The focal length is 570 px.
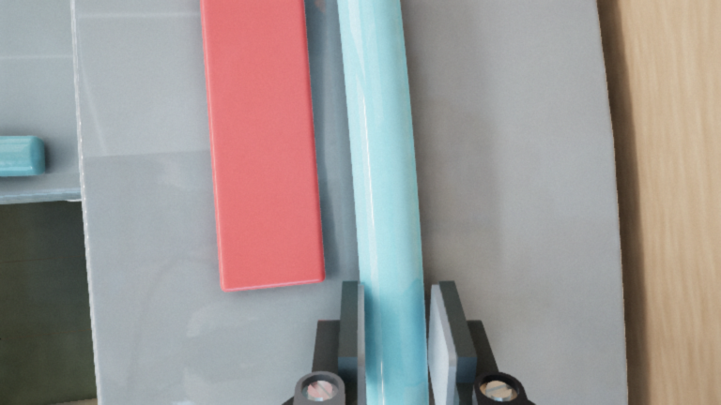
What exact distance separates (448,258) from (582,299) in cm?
5.5

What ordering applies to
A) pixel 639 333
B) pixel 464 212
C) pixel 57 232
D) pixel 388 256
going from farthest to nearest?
pixel 57 232
pixel 639 333
pixel 464 212
pixel 388 256

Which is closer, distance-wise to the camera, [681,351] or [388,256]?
[388,256]

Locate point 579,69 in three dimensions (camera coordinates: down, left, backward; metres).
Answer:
(-0.050, -0.082, -0.212)

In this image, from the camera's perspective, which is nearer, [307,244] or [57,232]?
[307,244]

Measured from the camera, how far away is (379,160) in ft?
0.565

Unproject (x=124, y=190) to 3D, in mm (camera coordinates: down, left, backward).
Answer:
(-4, 74, -177)

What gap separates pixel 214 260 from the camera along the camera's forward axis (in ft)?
0.599

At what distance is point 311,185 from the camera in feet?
0.611

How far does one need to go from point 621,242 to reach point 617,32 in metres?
0.086

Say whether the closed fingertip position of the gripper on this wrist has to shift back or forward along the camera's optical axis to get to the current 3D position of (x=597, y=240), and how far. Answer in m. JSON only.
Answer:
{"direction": "forward", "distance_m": 0.028}

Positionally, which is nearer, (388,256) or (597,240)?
(388,256)

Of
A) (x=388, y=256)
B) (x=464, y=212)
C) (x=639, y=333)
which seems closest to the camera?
(x=388, y=256)

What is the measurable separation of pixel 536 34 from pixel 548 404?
13.7 centimetres

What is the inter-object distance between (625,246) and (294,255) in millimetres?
141

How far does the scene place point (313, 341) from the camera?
0.189 metres

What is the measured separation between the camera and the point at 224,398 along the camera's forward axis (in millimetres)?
184

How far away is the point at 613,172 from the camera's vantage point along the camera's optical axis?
0.697 feet

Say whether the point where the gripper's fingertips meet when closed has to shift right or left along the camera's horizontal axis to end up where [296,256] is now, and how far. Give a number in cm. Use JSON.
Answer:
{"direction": "left", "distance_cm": 3.3}

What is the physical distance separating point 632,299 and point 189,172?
182 millimetres

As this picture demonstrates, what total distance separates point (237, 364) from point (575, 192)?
0.135 meters

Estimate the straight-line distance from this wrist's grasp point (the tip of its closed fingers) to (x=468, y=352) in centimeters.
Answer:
4.3

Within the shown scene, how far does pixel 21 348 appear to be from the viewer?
0.498 metres

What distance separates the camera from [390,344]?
0.174m

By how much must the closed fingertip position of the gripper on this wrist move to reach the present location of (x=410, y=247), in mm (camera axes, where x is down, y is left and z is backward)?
(-26, -4, 9)

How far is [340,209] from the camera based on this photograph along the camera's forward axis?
191 millimetres

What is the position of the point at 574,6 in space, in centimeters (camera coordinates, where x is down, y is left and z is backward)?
(-7.5, -8.1, -21.4)
